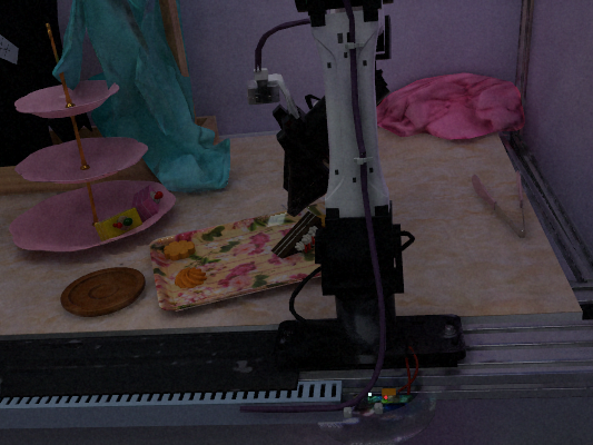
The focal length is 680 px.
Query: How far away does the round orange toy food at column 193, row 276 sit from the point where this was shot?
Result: 88.9 cm
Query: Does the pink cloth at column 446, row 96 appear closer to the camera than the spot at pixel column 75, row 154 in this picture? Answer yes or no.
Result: no
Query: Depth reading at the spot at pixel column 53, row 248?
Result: 99.6 cm
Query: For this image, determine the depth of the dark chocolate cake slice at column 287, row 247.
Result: 93.7 cm
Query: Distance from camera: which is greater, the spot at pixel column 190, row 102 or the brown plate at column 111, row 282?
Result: the spot at pixel column 190, row 102
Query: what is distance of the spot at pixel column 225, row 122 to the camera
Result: 148.1 cm
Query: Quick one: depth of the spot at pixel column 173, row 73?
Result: 118.2 cm
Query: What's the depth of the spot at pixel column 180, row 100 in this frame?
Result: 118.4 cm
